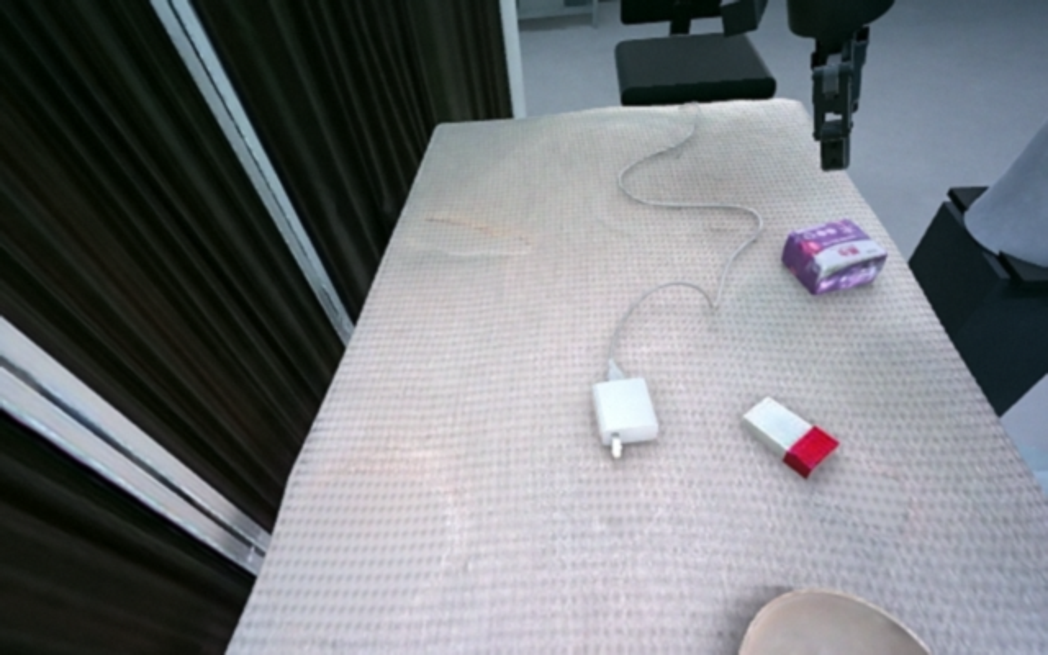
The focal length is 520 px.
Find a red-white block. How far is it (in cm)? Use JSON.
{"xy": [760, 423], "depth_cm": 45.5}
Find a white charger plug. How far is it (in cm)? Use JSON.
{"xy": [637, 423], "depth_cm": 45.2}
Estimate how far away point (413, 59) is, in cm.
110.2
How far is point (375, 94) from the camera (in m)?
1.085
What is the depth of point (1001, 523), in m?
0.396
